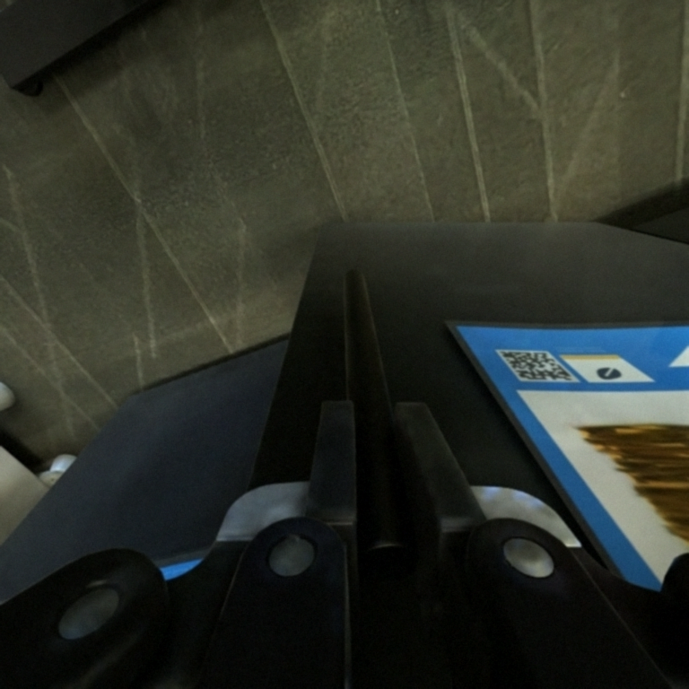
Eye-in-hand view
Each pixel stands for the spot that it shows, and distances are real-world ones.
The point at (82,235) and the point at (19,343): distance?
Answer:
A straight line from the point at (82,235) to the point at (19,343) would be 28.7 centimeters long.
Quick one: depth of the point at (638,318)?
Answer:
The estimated depth of the point at (638,318) from the camera is 22.5 centimeters.
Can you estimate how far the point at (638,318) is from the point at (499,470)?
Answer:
The segment joining the point at (499,470) and the point at (638,318) has a length of 18.7 centimeters.
